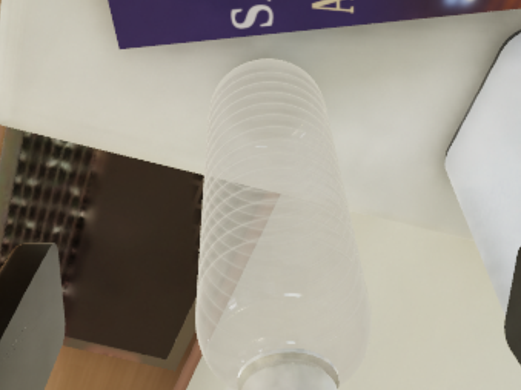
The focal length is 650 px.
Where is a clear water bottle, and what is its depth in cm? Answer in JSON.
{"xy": [263, 304], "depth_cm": 20.0}
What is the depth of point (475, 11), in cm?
29.2
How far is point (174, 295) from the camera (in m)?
1.339
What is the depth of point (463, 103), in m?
0.347
